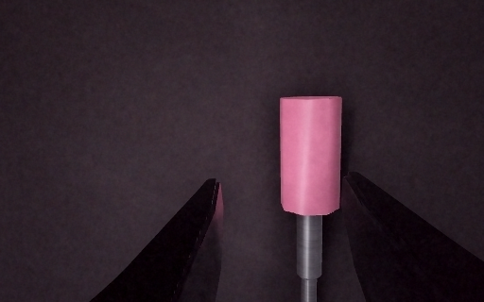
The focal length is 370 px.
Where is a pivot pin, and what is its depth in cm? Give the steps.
Pixel: (317, 134)
Opposite edges: (280, 199), (339, 199)
Size in the image = 339 - 280 = 59 px
Actual size ≈ 1.7 cm
Depth = focal length × actual size / size in the image = 370 × 1.7 / 59 = 10.7 cm
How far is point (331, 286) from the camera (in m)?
0.128
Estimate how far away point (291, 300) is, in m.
0.128
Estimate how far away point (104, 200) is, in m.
0.123
